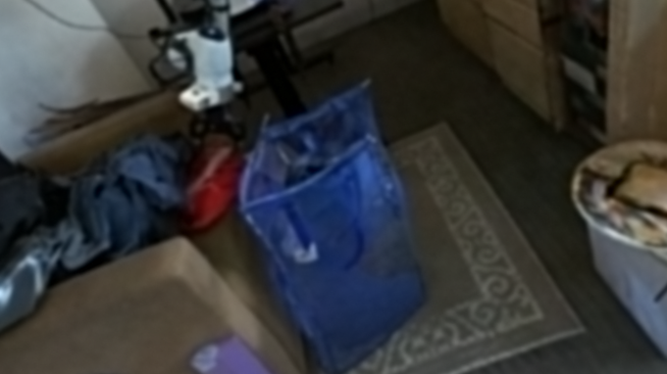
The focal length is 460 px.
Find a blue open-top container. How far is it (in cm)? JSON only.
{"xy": [322, 297], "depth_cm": 108.2}
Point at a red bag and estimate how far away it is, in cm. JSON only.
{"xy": [212, 180], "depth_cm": 128.0}
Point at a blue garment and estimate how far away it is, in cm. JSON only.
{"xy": [146, 161], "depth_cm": 113.0}
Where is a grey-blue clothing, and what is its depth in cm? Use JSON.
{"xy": [27, 257], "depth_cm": 79.1}
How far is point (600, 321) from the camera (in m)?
1.140
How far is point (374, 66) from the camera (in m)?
2.516
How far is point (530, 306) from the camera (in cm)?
122.0
